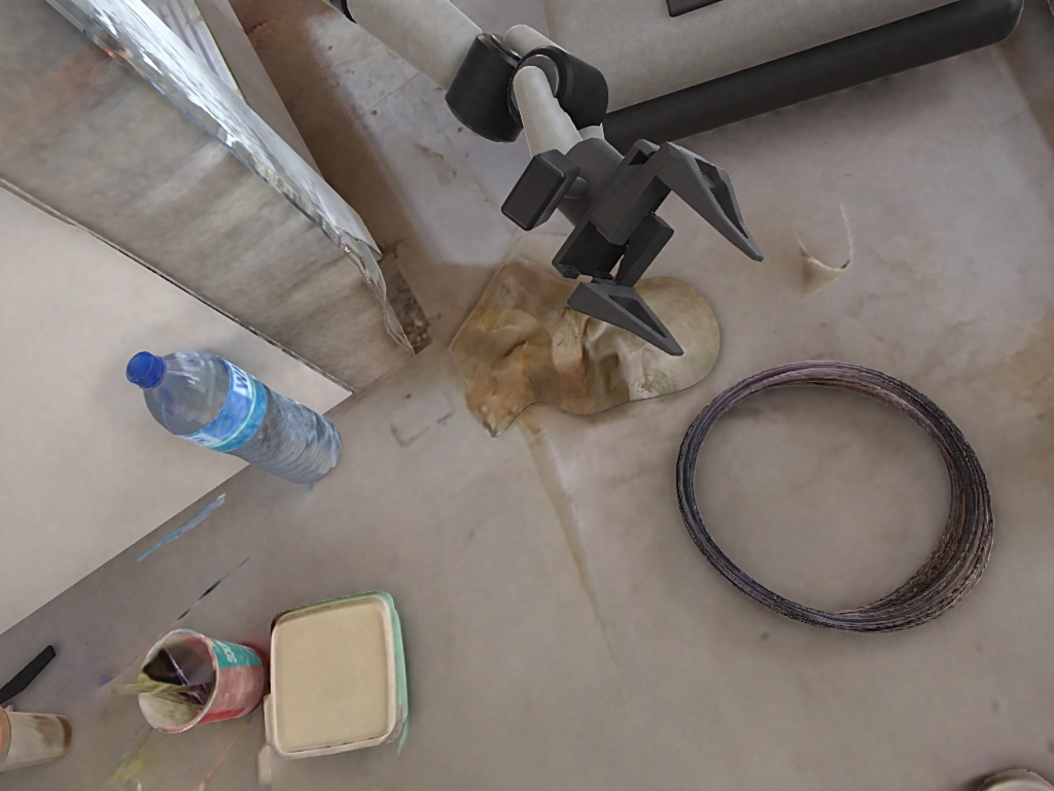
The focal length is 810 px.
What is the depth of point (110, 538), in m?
1.061
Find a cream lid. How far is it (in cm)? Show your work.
Position in the image: (355, 646)
Edge pixels: (323, 601), (338, 752)
Span in the image = √((338 − 323)² + (752 − 601)²) = 152 px
True span ≈ 15.9 cm
Depth = focal length × true span ÷ span in the image = 810 × 15.9 ÷ 152 = 84.7 cm
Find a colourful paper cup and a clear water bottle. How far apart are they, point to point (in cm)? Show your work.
Colourful paper cup: at (171, 653), depth ≈ 92.8 cm
Clear water bottle: at (304, 453), depth ≈ 96.0 cm
Offset in the image plane ≈ 26.9 cm
Depth offset = 96.0 − 92.8 = 3.2 cm
Total distance = √(offset in the image plane² + depth offset²) = √(26.9² + 3.2²) = 27.1 cm
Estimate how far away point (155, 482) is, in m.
1.009
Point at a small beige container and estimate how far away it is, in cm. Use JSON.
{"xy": [44, 745], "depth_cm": 99.3}
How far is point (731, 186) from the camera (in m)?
0.528
